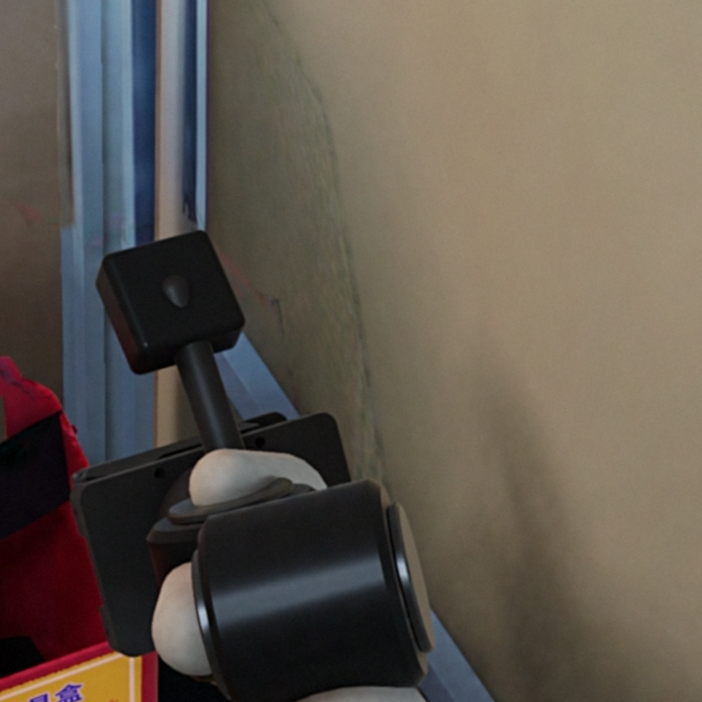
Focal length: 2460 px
Point x=13, y=201 and point x=262, y=550: distance? Measure in millimetres.
Answer:
460 millimetres
Point x=170, y=103 — depth? Measure in millimetres.
Answer:
1177 millimetres
distance from camera to point x=460, y=105? Measure in millimetres.
Answer:
901 millimetres
In this picture, how far from the camera is point x=13, y=201? Measure in millimetres.
Answer:
1140 millimetres
